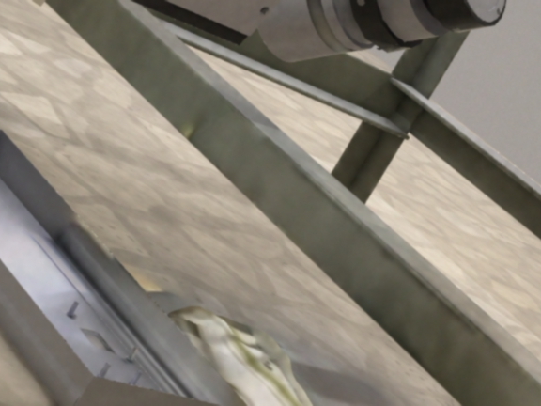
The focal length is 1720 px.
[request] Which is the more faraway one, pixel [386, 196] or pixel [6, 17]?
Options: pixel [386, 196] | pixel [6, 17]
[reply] pixel [386, 196]
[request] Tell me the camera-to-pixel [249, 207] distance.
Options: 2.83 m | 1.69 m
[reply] 1.69 m
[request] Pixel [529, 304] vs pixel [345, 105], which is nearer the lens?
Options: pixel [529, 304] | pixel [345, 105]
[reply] pixel [345, 105]
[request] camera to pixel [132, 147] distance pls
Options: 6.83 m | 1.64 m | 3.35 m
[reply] 1.64 m
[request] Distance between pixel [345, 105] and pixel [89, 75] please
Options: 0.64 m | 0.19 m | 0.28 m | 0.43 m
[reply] 0.28 m
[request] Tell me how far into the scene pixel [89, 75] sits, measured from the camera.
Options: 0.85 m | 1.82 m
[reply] 1.82 m
